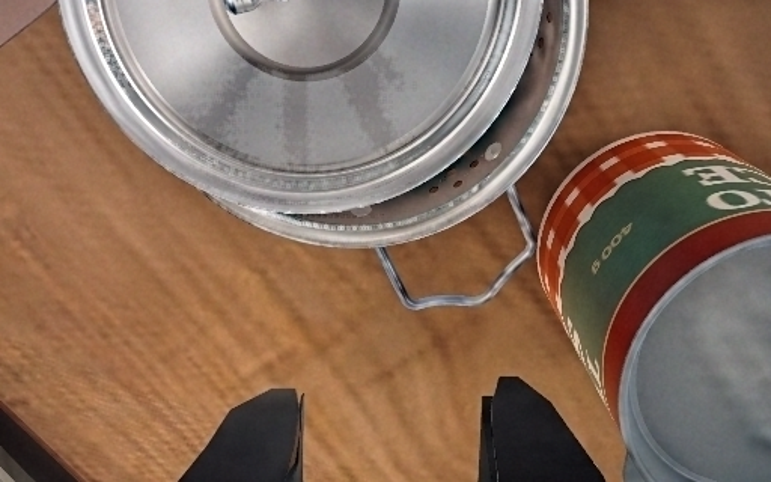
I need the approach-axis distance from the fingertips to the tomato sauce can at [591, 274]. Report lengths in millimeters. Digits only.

53

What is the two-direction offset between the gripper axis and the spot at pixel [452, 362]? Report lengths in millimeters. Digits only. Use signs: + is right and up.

[18, -42]

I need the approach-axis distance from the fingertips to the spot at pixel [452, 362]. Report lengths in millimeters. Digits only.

98

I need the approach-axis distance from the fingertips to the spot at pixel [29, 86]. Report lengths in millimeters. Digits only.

99

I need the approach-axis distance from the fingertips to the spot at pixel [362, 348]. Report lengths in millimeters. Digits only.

98

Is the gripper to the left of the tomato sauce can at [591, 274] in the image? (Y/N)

Y.

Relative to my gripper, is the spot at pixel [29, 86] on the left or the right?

left

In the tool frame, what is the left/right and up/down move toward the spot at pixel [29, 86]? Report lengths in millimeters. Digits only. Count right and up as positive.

[-93, 40]

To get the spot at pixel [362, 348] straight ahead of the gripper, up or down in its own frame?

down

